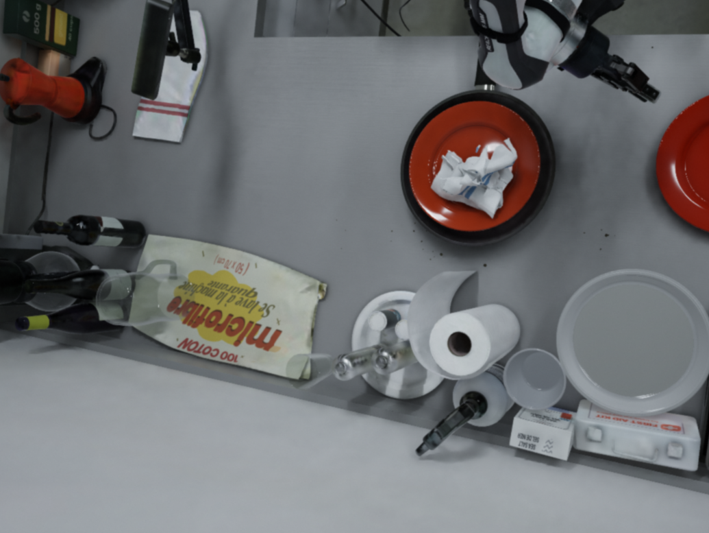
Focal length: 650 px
Prompt: how far is it the large plastic bowl seen at (659,366) to the yellow printed cloth seen at (228,328)
Measure in m. Leave out the unit.
Response: 0.95

Prompt: How far does the camera sit from the large plastic bowl seen at (659,366)? Measure in m. Leave out the unit.
Response: 1.19

Prompt: What's the camera's distance to the yellow printed cloth seen at (228,328)? Measure in m. Leave out the unit.
Response: 1.58

Prompt: The point at (523,213) — depth? Measure in m. Leave out the unit.
Response: 1.29

Prompt: How long would a straight line from the point at (87,514) to the point at (451,84) be? Measure in m. Leave out the unit.
Response: 1.04

Prompt: Work out how far the point at (687,485) is from the camera's viewpoint. Measure in m. Leave out the unit.
Response: 1.10

